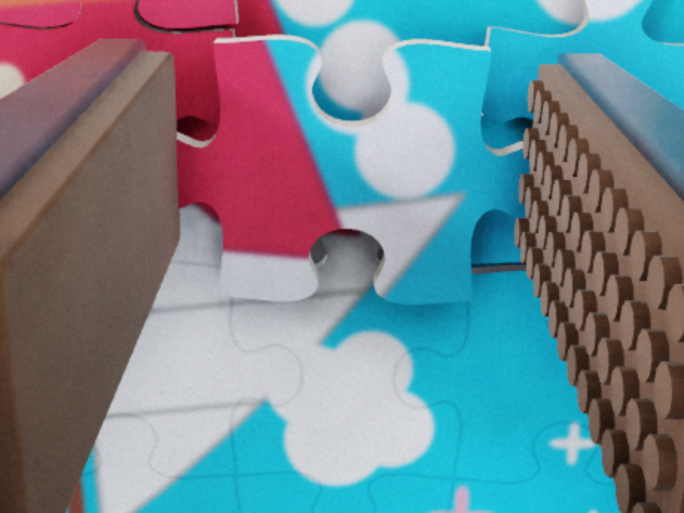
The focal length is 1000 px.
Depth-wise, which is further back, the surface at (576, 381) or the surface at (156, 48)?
the surface at (156, 48)
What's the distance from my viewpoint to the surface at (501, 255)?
11.7 cm
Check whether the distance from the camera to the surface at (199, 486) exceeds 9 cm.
yep
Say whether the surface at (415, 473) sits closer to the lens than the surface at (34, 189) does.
nope
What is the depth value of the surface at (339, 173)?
10.3 cm
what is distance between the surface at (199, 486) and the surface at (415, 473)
2.7 cm
